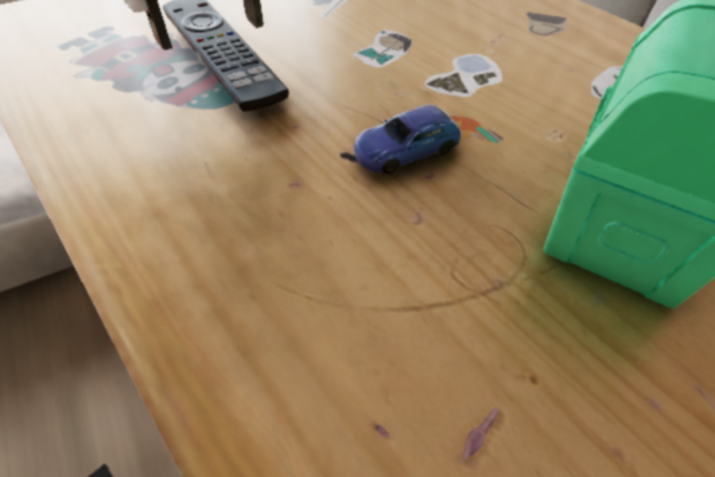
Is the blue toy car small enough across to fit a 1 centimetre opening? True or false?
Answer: false
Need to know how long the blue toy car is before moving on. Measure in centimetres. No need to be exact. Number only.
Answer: 7
